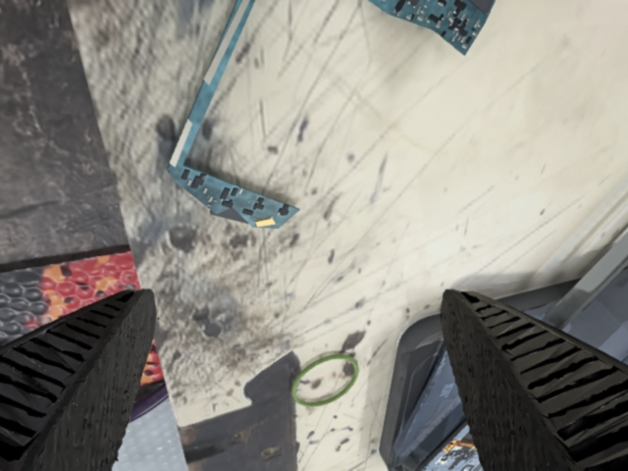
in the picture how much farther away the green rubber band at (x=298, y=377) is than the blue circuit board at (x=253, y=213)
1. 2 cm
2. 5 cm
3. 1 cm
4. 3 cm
2.
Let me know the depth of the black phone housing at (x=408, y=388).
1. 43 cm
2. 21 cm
2.
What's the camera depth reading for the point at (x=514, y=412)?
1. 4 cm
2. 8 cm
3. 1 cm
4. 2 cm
2.
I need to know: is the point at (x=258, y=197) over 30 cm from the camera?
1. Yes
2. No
2.
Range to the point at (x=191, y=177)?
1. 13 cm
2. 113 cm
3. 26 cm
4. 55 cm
1.
